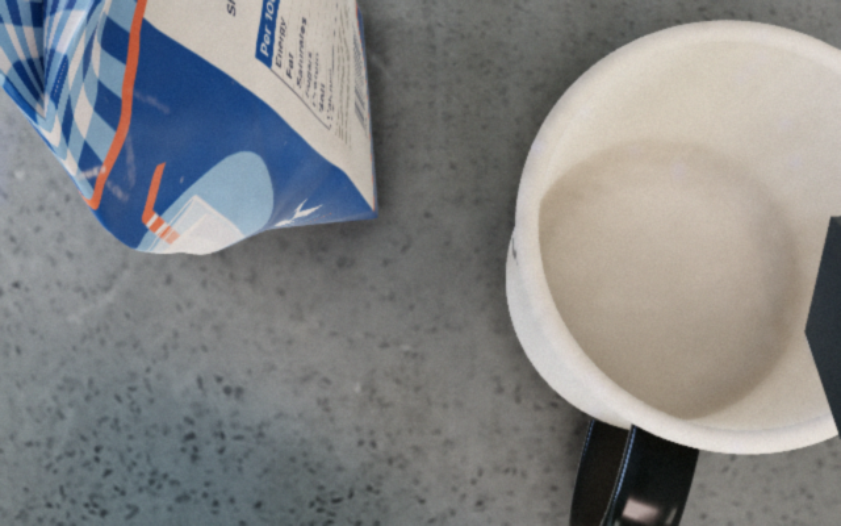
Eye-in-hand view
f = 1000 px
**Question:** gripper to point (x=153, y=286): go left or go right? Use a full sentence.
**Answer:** To bring the tool in line with point (x=153, y=286), nudge it left.

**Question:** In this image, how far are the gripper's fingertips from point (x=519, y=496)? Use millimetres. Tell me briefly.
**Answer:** Right now, point (x=519, y=496) is 226 mm from the gripper tips.

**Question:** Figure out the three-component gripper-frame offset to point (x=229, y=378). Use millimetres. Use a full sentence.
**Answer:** Seen from the gripper's frame, the fingertips reach point (x=229, y=378) by moving 48 mm left, 135 mm down and 175 mm forward.

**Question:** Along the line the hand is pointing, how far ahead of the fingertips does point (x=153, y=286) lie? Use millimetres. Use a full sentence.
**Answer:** The fingertips would draw level with point (x=153, y=286) after a forward move of 192 mm.

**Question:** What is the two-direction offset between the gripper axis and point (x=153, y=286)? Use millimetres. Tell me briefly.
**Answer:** Shift 72 mm left and 113 mm down.

